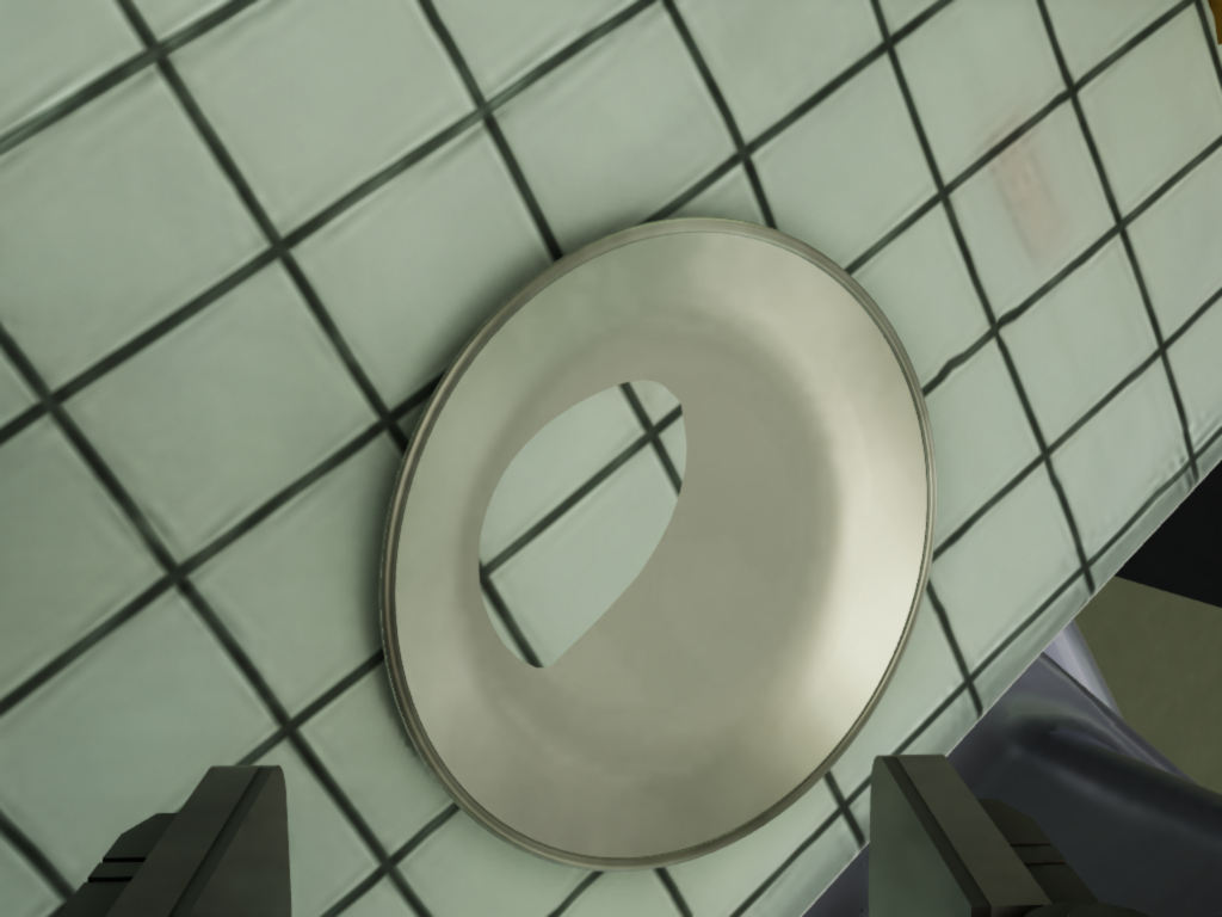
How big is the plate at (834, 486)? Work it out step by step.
Physical size ≈ 13.4 cm
Edges: (533, 855), (782, 232)
Size in the image = √((782 - 533)² + (855 - 232)²) = 671 px
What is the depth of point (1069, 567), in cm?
36.9
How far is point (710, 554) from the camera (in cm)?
30.6
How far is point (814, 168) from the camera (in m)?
0.302
